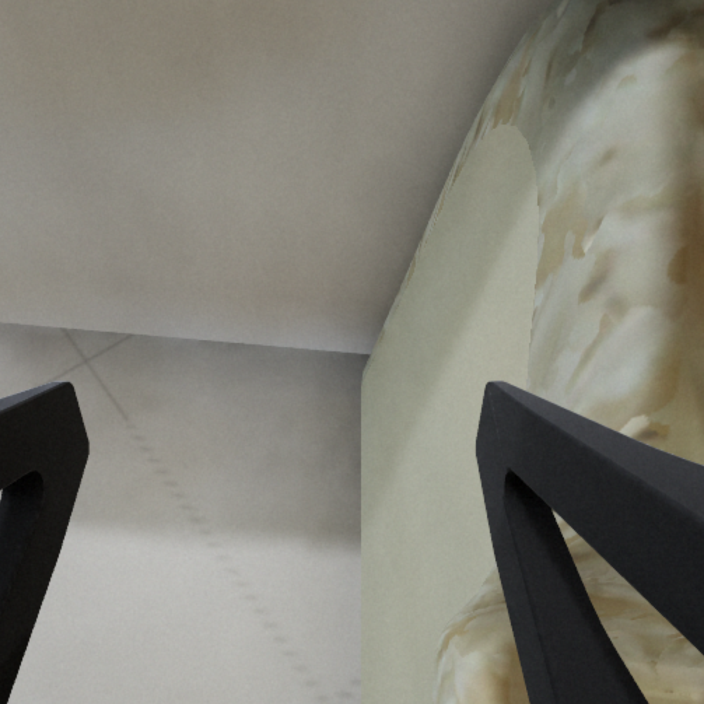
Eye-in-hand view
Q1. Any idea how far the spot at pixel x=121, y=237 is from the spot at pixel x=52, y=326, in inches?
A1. 13.4 inches

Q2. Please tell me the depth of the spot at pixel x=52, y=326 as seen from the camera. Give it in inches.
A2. 39.8 inches

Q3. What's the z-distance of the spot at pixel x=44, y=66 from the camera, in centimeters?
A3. 54.8 centimeters

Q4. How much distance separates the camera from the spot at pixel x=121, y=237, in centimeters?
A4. 78.3 centimeters

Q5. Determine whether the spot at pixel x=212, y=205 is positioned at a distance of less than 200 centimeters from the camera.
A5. yes

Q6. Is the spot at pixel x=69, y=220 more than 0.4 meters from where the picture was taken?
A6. yes

